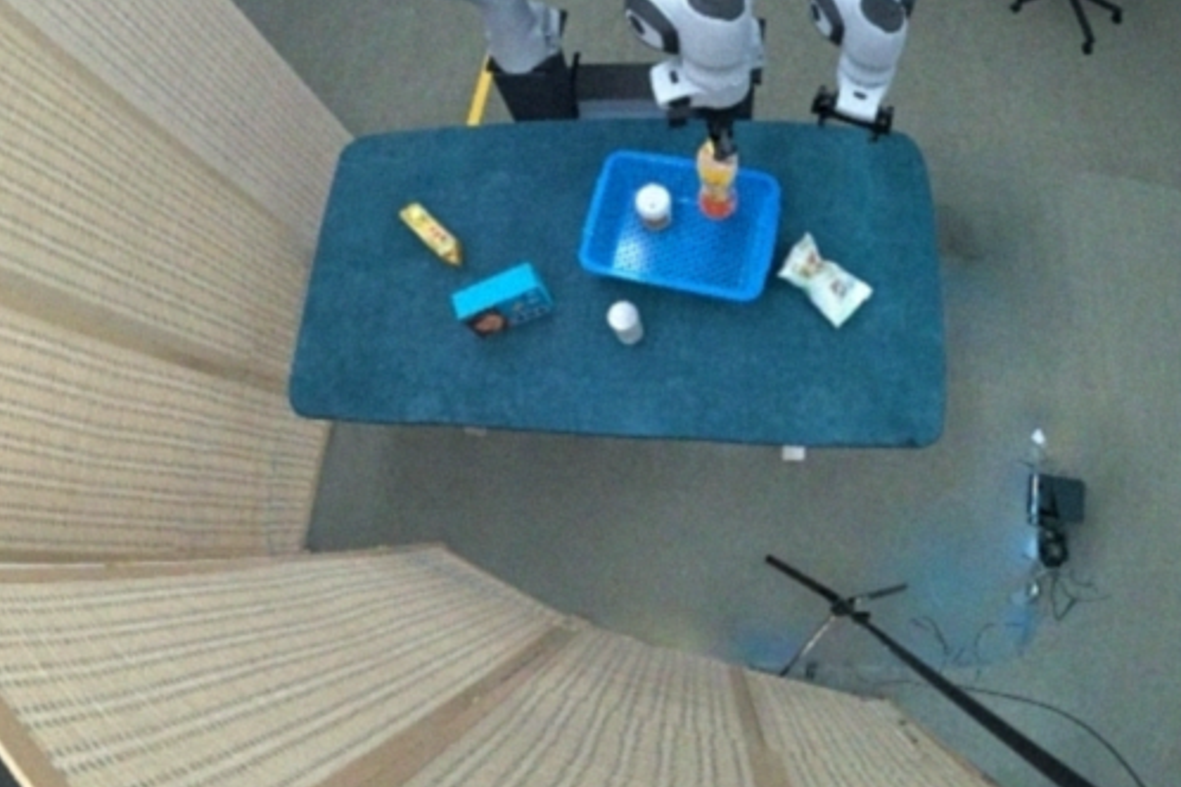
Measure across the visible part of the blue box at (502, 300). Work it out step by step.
Physical span ~ 17.7 cm
Edge pixels: (457, 319), (544, 284)
Apparent span = sqrt((544 - 457)**2 + (319 - 284)**2) = 94 px
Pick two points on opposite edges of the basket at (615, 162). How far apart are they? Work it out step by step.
Physical span ~ 36.0 cm
Edge pixels: (590, 205), (775, 241)
Apparent span = sqrt((775 - 590)**2 + (241 - 205)**2) = 188 px
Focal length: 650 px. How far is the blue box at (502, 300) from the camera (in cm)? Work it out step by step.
Depth = focal length * physical span / apparent span = 650 * 17.7 / 94 = 122.4 cm
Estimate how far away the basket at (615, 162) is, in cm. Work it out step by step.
Depth = focal length * physical span / apparent span = 650 * 36.0 / 188 = 124.5 cm
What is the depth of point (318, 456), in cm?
206.5
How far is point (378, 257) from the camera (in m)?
1.41
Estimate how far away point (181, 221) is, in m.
1.40
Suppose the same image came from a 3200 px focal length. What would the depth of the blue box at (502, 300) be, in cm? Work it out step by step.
Depth = focal length * physical span / apparent span = 3200 * 17.7 / 94 = 602.6 cm
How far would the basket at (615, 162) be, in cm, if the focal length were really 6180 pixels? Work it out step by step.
Depth = focal length * physical span / apparent span = 6180 * 36.0 / 188 = 1183.4 cm
